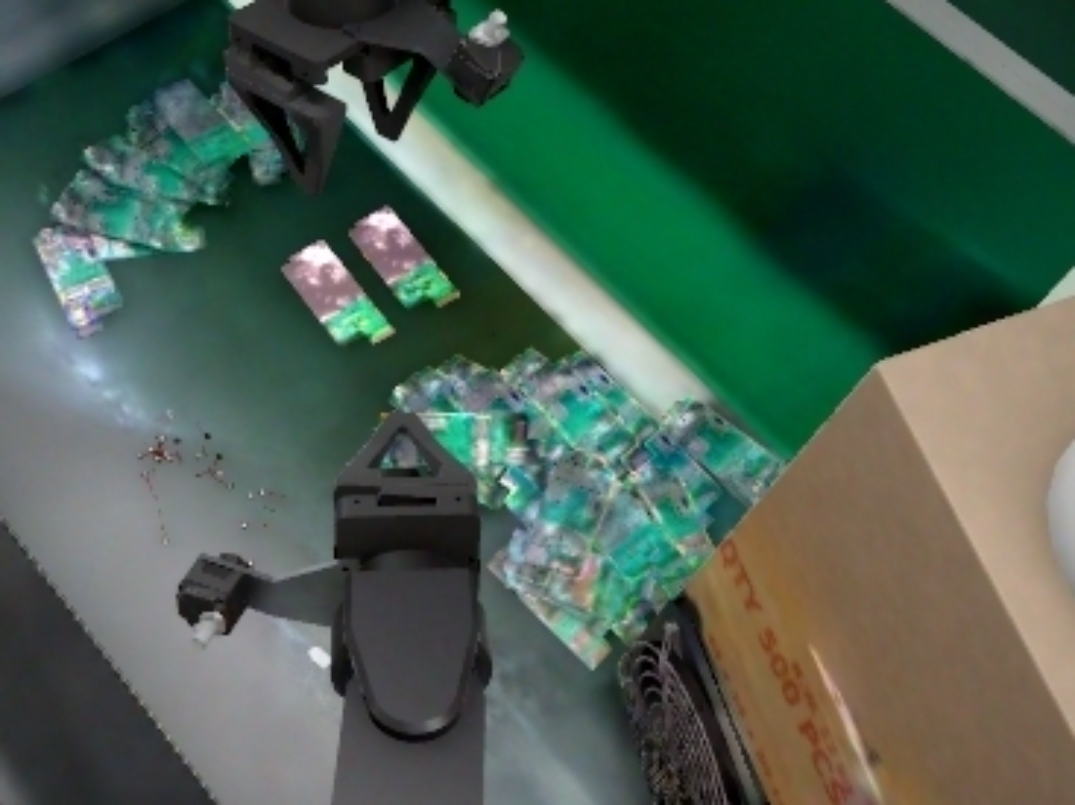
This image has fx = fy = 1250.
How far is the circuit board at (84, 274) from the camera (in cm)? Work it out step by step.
Physical size ≈ 3.9 cm
Endpoints: (54, 289), (105, 264)
Size in the image = √((105 - 54)² + (289 - 264)²) = 57 px
Depth = focal length × physical size / size in the image = 1250 × 3.9 / 57 = 85.5 cm
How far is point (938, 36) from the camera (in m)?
1.07
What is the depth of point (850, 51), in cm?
106.0
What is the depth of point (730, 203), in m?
0.97
